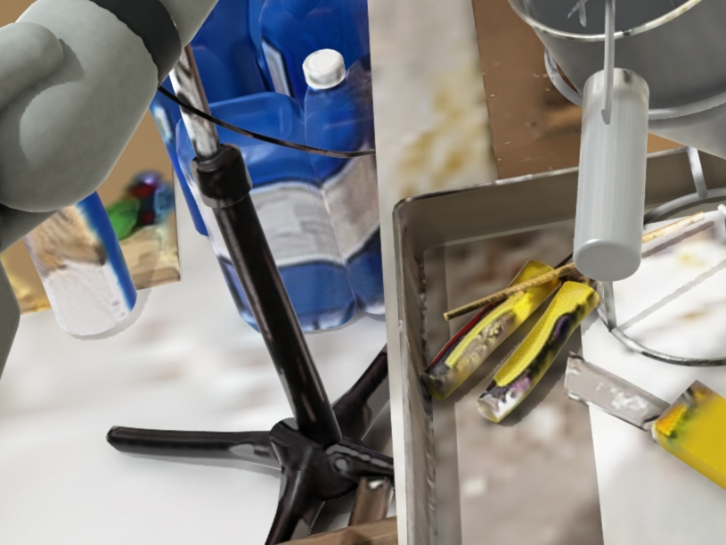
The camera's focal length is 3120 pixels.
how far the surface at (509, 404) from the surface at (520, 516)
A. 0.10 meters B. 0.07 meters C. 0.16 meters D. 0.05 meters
B.
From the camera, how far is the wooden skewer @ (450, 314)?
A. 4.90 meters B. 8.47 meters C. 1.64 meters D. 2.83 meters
C.
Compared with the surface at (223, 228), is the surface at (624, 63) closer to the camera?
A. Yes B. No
A.
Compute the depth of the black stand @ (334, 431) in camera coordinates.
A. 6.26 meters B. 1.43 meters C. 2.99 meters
C.
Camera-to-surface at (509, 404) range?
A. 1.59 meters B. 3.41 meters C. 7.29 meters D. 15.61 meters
A.
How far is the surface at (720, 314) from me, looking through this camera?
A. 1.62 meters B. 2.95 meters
A.
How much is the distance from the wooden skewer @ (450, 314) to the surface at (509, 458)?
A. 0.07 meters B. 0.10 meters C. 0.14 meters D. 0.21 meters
B.
